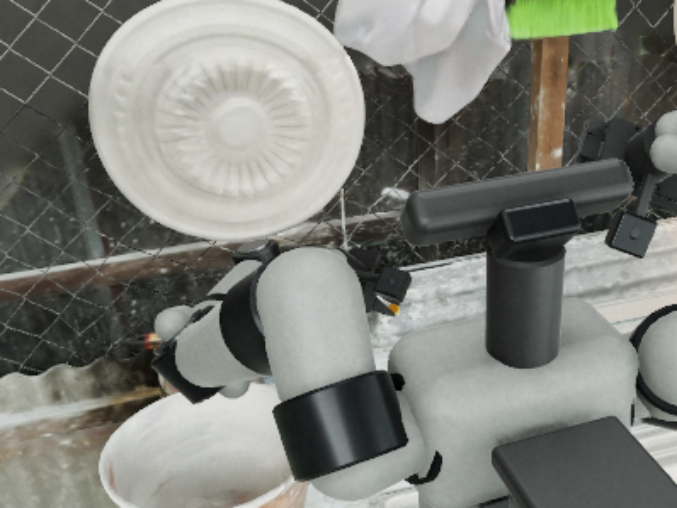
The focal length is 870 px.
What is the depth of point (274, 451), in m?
1.159
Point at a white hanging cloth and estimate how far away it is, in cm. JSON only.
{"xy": [422, 12], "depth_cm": 132.5}
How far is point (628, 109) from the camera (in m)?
1.871
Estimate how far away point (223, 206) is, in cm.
141.8
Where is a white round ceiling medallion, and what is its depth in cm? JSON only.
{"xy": [252, 80], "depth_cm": 129.7}
